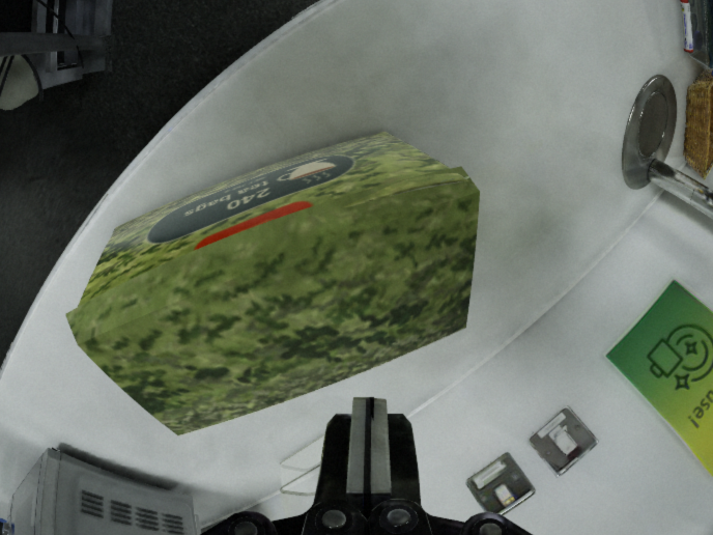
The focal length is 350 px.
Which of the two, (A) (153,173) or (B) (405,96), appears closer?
(A) (153,173)

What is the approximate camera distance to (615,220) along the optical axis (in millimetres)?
507

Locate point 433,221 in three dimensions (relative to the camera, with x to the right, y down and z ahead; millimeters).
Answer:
(42, -25, 185)

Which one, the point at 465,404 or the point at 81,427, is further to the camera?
the point at 465,404

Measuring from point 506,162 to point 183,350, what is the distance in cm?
35.6

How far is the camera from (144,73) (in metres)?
0.819

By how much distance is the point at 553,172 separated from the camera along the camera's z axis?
1.264ft

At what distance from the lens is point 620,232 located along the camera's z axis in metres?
0.539

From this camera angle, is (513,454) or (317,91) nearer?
(317,91)

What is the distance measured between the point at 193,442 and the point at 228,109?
0.460m

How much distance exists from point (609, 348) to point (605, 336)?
0.081 feet

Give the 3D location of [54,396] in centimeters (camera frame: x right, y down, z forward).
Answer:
(-39.2, 16.6, 30.8)

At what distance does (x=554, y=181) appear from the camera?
1.297 feet

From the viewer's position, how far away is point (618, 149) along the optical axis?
1.339 ft

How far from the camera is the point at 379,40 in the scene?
23.9cm

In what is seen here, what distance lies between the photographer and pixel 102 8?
1.931 ft

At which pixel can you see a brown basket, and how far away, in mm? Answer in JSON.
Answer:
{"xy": [712, 94], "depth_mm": 407}

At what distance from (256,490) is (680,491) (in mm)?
760
